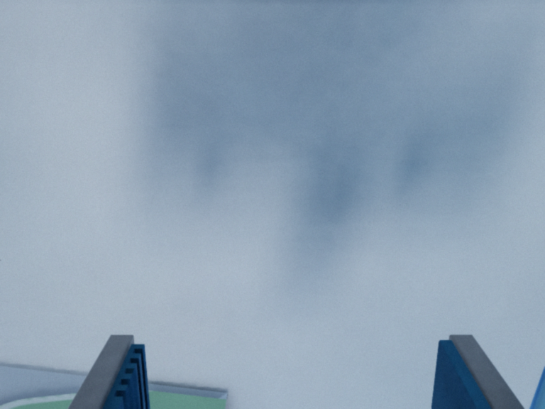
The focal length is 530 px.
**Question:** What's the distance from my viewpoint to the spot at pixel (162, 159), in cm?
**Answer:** 23.3 centimeters

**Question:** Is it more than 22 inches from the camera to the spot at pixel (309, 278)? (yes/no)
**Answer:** no

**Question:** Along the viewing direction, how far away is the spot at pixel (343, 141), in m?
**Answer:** 0.233 meters

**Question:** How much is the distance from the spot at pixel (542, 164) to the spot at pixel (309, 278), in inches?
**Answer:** 4.7 inches

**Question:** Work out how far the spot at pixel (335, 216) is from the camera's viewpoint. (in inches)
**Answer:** 9.6 inches

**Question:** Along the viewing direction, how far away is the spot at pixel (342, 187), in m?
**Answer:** 0.239 meters

